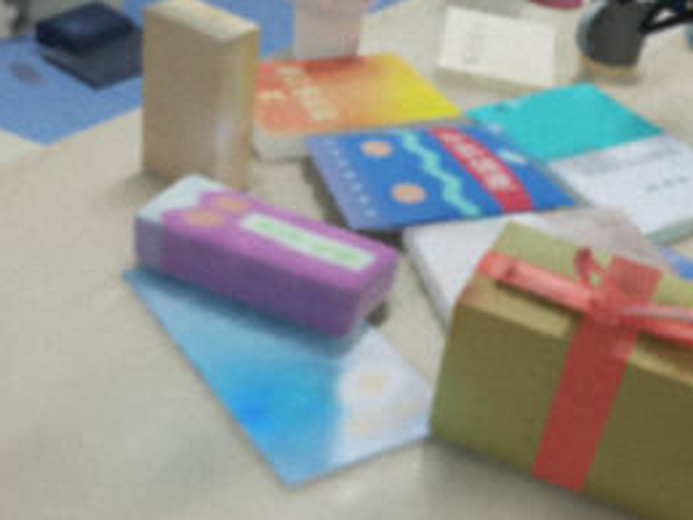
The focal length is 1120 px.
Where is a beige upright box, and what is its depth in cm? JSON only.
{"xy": [198, 76], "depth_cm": 96.6}
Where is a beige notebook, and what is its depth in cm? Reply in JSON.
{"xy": [529, 52], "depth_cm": 137.7}
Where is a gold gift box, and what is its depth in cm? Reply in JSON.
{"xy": [513, 385], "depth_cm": 77.4}
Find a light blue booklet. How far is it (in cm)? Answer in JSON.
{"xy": [235, 345], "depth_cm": 86.7}
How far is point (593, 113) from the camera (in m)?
1.26
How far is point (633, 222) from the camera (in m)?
1.06
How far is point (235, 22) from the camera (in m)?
0.97
